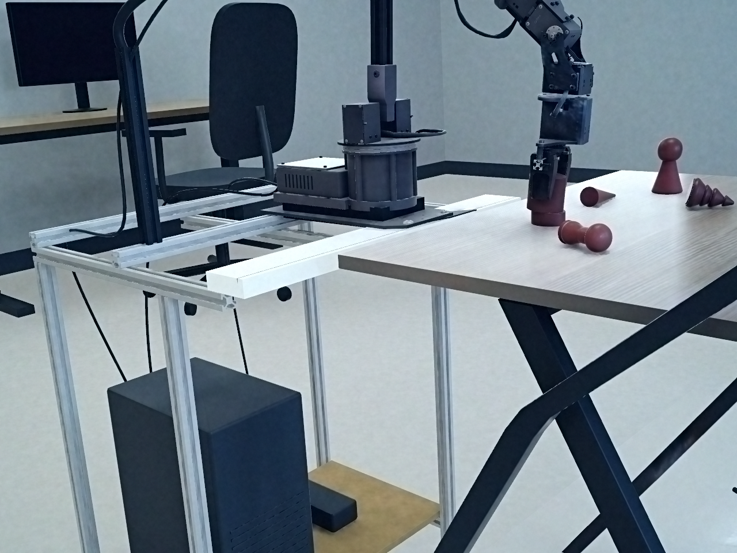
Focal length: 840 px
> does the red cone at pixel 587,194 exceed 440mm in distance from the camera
Yep.
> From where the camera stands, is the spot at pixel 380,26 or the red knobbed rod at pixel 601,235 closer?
red knobbed rod at pixel 601,235
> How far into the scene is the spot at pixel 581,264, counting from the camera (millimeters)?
768
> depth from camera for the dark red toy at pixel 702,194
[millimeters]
973
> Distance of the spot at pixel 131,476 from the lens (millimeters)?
1216
